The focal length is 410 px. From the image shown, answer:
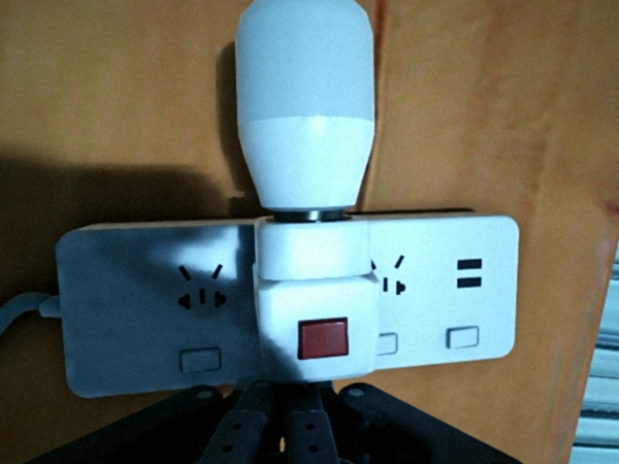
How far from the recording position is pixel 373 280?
133mm

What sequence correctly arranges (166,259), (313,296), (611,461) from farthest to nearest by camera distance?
(611,461) → (166,259) → (313,296)

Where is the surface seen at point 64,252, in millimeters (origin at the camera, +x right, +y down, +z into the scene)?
(-99, 8, 167)

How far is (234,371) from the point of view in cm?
18.5

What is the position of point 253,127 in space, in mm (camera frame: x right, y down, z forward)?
(-18, -33, 129)

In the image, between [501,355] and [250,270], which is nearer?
[250,270]

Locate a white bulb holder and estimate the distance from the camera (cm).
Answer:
(325, 330), 13.0 cm

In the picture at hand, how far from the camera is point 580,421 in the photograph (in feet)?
0.858

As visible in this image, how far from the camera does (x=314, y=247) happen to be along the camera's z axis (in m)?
0.130

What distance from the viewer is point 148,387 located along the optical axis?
180mm

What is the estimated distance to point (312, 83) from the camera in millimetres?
121

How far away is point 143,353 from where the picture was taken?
178mm

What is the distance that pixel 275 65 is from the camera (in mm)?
122

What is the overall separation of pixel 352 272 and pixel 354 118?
4.9 centimetres

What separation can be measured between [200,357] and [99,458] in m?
0.077

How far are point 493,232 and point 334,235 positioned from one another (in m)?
0.106

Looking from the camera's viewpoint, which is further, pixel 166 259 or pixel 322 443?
pixel 166 259

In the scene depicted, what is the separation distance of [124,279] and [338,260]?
9.7 cm
